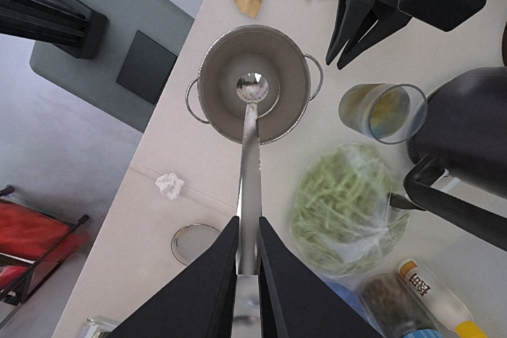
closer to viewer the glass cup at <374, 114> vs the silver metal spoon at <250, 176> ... silver metal spoon
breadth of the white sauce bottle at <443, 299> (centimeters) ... 5
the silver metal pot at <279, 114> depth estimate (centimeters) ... 31
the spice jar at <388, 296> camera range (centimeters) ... 42
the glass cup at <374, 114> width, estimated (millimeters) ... 71
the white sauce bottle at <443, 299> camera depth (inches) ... 15
